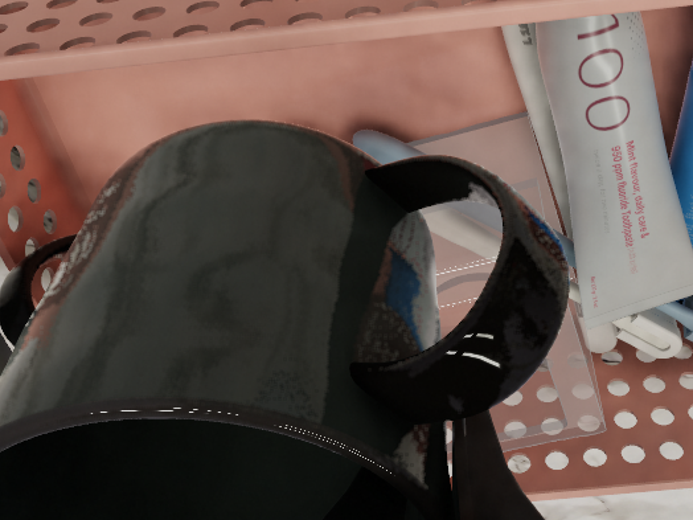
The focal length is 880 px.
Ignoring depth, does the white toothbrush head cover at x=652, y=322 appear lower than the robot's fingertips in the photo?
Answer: no
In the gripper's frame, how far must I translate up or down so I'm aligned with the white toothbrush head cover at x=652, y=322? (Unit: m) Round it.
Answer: 0.05 metres down
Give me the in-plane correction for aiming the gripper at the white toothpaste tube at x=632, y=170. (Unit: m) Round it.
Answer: 0.07 metres right / 0.03 metres up
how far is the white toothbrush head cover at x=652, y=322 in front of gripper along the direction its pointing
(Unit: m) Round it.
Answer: about 0.17 metres
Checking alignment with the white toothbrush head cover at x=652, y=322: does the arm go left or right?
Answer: right
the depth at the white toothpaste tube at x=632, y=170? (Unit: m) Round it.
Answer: about 0.30 metres
